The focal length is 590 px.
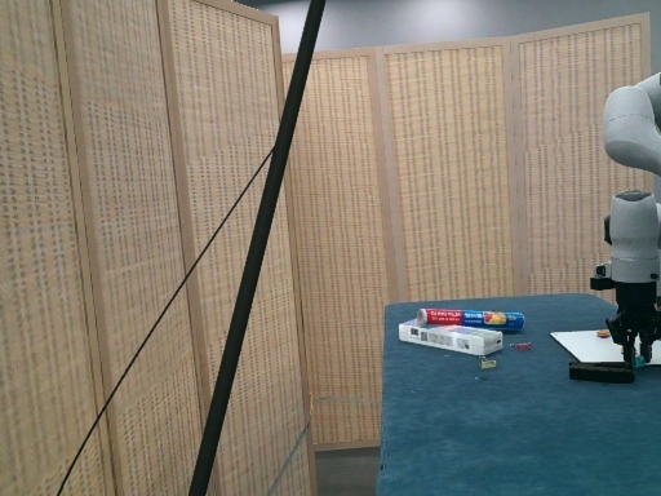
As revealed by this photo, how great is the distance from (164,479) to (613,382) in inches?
38.03

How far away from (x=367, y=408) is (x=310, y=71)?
1.43 meters

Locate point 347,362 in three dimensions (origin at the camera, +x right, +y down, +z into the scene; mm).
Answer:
(74, 486, 2530)

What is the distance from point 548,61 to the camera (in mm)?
2363

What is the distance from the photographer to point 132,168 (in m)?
1.26

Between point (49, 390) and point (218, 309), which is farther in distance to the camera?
point (218, 309)

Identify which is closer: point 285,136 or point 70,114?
point 285,136

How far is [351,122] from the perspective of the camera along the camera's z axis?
7.998 feet

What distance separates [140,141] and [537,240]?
5.679 ft

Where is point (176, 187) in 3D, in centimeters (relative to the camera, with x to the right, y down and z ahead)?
(-38.8, -15.1, 149.5)

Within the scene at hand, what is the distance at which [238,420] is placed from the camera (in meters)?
1.71

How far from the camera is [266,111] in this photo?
1848 mm

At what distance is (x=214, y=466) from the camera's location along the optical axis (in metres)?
1.62

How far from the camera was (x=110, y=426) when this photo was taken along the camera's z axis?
1.09 metres

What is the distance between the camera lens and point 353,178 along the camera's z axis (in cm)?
245.9

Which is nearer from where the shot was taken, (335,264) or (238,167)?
(238,167)

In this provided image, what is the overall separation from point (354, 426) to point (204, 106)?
155.3cm
